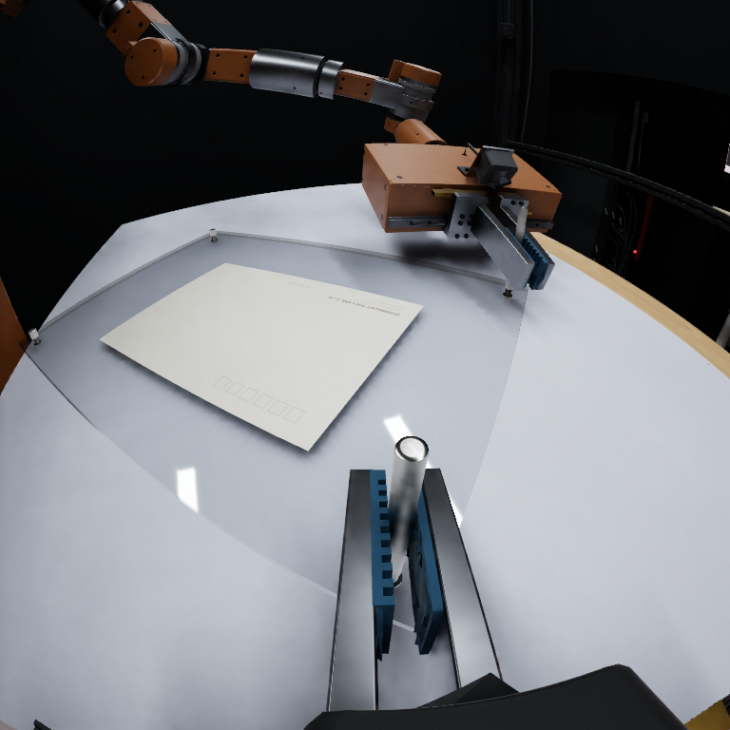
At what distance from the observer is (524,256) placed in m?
0.210

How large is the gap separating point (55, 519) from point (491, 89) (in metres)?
1.727

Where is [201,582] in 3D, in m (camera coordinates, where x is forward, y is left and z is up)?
(0.099, 0.055, -0.073)

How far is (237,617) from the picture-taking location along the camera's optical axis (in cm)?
9.1

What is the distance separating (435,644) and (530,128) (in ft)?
5.278

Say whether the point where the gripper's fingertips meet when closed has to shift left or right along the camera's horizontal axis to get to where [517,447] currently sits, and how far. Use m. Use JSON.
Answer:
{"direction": "right", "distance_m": 0.058}

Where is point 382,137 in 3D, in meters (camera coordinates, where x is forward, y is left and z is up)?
(1.175, -0.065, 0.843)

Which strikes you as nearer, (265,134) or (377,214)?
(377,214)

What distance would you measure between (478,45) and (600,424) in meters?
1.603

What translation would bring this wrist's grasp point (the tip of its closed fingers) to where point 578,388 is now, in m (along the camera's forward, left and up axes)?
(0.079, -0.108, 0.026)

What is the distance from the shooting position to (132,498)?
12.2 cm

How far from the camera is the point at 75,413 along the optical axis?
157mm

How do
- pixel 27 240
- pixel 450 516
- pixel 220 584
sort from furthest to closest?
pixel 27 240
pixel 220 584
pixel 450 516

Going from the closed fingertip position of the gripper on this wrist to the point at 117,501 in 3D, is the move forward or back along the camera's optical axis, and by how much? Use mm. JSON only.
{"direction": "forward", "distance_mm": 24}

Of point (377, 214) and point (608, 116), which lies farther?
point (608, 116)

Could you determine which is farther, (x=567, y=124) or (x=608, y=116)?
(x=567, y=124)

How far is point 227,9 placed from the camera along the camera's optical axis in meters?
0.705

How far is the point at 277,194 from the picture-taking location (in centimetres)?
55.4

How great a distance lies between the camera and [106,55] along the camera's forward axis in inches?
25.48

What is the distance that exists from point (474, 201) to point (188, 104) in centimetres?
115.6

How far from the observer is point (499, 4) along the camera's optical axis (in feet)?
2.858

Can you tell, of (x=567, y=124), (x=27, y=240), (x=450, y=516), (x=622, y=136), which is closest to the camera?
(x=450, y=516)

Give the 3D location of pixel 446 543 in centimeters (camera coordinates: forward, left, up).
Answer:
(6.8, -1.7, -3.7)

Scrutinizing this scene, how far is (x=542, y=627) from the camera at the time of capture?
0.086 metres

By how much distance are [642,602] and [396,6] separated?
1566 mm

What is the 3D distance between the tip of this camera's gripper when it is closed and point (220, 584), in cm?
6.6

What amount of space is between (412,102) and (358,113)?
3.144ft
